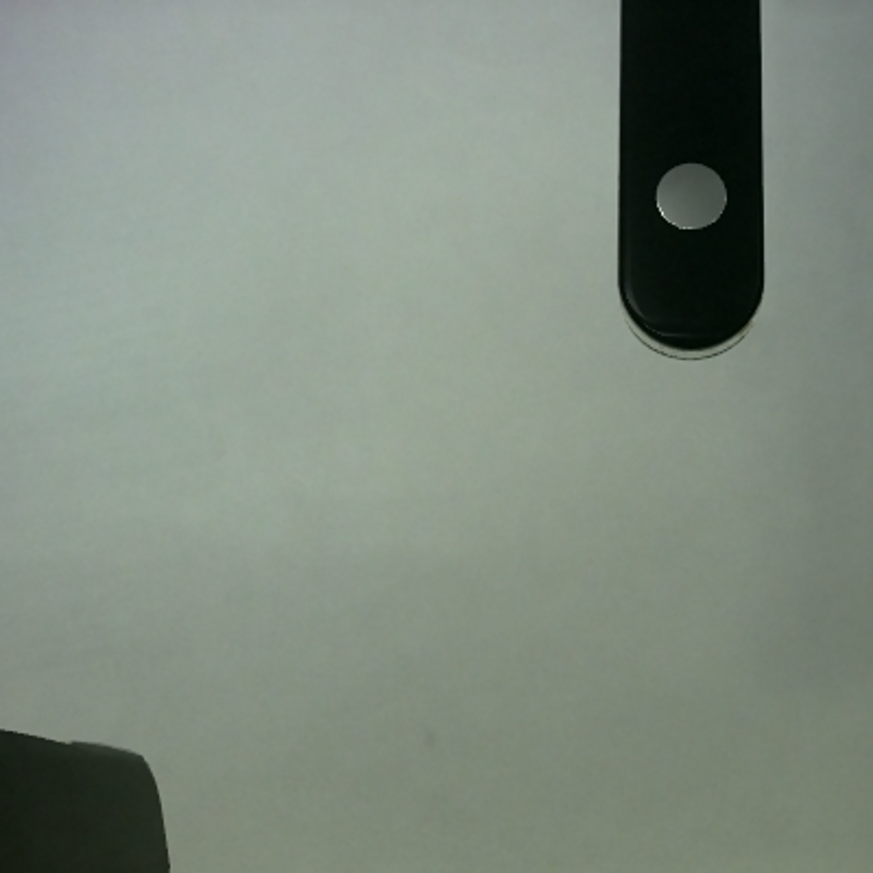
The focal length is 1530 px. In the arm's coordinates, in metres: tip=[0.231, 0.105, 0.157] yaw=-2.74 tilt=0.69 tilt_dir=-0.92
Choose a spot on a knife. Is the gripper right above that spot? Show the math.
Knife: pixel (692, 180)
Going straight down, the gripper lands at: (757, 771)
Offset right in the picture ~ 0.009 m (measured in the arm's xy plane; from this camera angle, the point appears left of the landing spot)
Offset up in the picture ~ 0.052 m
Picture right, in the arm's axes = (cos(yaw), sin(yaw)) = (cos(-2.74), sin(-2.74)) = (-0.920, -0.391)
Picture up, in the arm's axes = (-sin(yaw), cos(yaw)) = (0.391, -0.920)
Move = offset right * picture right + offset up * picture up = 0.009 * (-0.920, -0.391) + 0.052 * (0.391, -0.920) = (0.012, -0.051) m
Goal = tip + move = (0.231, 0.105) + (0.012, -0.051) = (0.243, 0.054) m
Length of the move = sqrt(0.012**2 + (-0.051)**2) = 0.052 m
Lined up (within 0.02 m)? 0.052 >= 0.02, so no
